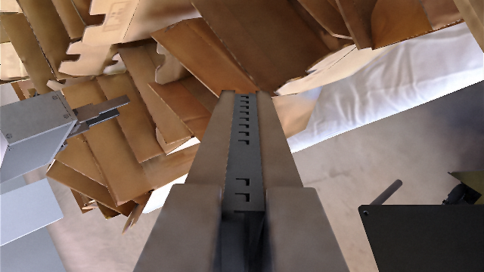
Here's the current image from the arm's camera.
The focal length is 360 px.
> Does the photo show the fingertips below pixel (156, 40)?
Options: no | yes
yes
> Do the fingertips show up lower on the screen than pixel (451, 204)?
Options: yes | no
no
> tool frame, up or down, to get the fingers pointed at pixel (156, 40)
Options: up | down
down
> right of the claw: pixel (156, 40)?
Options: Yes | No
No
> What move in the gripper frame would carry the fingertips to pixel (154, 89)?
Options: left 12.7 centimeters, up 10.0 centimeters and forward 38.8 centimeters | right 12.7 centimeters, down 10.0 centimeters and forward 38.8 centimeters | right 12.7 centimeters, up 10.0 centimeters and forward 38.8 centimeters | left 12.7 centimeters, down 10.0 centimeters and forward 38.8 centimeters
left 12.7 centimeters, down 10.0 centimeters and forward 38.8 centimeters
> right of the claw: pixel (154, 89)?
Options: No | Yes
No
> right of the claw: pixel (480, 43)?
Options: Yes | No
Yes
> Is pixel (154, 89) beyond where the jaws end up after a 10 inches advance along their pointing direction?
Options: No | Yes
Yes
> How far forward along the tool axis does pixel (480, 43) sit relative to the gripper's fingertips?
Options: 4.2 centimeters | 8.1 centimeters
8.1 centimeters
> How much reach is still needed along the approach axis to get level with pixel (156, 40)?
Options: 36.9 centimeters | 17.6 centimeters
36.9 centimeters
